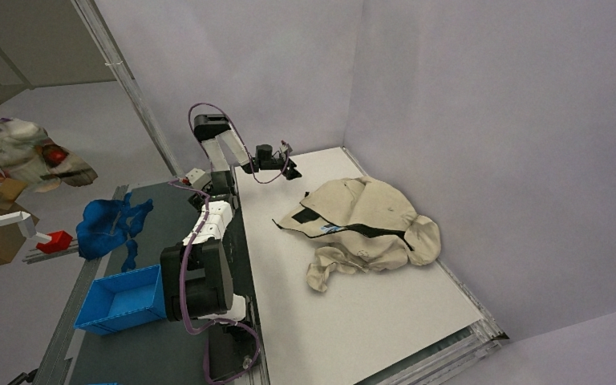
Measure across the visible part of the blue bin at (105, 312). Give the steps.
True span: about 17.1 cm
Edges: (111, 275), (124, 328)
Span in pixels = sqrt((124 - 111)^2 + (328 - 275)^2) = 55 px
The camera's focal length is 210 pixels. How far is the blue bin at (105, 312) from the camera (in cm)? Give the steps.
Distance = focal length * true span / span in pixels = 210 * 17.1 / 55 = 65.3 cm
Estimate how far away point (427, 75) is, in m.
0.729
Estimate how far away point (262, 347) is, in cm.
63.5
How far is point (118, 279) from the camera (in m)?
0.692
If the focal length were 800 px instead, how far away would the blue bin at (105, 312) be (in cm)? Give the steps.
Distance = focal length * true span / span in pixels = 800 * 17.1 / 55 = 248.7 cm
